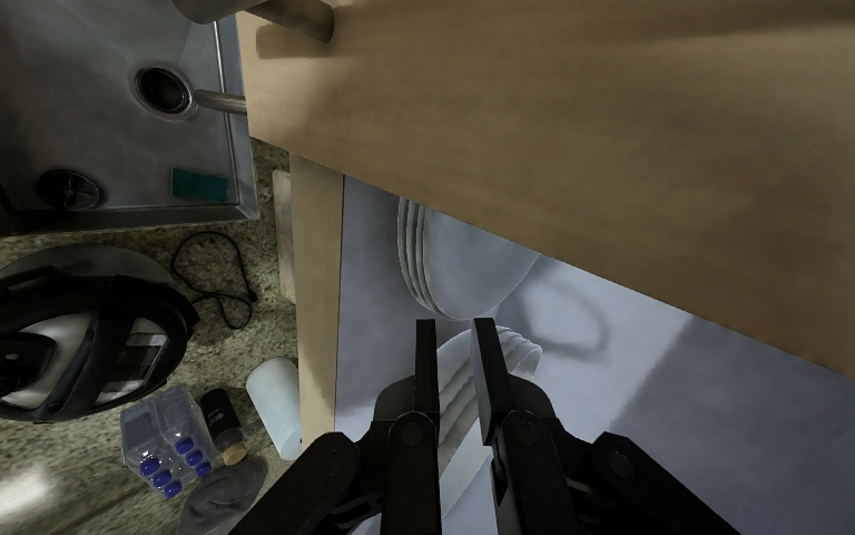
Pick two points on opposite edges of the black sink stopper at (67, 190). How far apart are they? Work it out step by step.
Real size: about 8.6 cm
Opposite edges: (61, 209), (74, 171)
Size in the image = sqrt((74 - 61)^2 + (209 - 171)^2) = 40 px
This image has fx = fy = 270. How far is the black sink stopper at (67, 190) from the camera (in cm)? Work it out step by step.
Depth = focal length * real size / size in the image = 270 * 8.6 / 40 = 58.0 cm
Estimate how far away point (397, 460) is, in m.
0.062
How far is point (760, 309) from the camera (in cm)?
3.7
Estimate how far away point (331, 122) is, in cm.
9.7
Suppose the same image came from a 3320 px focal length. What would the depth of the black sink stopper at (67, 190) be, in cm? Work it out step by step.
Depth = focal length * real size / size in the image = 3320 * 8.6 / 40 = 713.8 cm
